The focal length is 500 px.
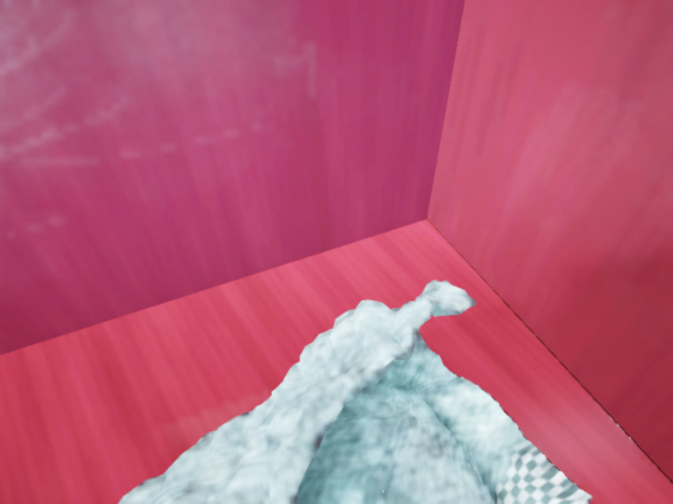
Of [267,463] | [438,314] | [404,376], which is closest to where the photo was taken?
[267,463]

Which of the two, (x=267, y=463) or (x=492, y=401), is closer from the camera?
(x=267, y=463)

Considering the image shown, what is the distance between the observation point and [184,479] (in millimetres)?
94

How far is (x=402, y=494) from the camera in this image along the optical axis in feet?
0.352

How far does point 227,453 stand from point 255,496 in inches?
0.75

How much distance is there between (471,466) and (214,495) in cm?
6.6

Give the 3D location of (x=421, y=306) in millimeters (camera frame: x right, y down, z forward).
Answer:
(18, 11, 105)

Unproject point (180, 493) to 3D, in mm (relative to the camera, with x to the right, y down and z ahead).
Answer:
(-25, 39, 81)

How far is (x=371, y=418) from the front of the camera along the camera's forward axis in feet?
0.401

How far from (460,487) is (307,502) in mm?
34

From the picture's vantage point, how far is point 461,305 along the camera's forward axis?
4.45 inches

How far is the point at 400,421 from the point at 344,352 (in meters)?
0.030

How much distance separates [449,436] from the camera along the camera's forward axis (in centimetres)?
12.3

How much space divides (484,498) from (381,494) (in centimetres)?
2.2

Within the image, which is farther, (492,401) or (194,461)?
(492,401)

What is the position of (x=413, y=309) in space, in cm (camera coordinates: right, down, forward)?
(1.6, 1.2, 10.5)

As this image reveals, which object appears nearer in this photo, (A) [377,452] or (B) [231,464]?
(B) [231,464]

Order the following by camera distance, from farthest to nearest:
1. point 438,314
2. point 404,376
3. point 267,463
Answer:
point 404,376, point 438,314, point 267,463

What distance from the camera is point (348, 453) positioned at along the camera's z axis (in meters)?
0.117

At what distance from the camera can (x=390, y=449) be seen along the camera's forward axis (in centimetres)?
11.6

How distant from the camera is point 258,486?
0.079 metres

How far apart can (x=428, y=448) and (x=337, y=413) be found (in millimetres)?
43

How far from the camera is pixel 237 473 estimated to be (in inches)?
3.26
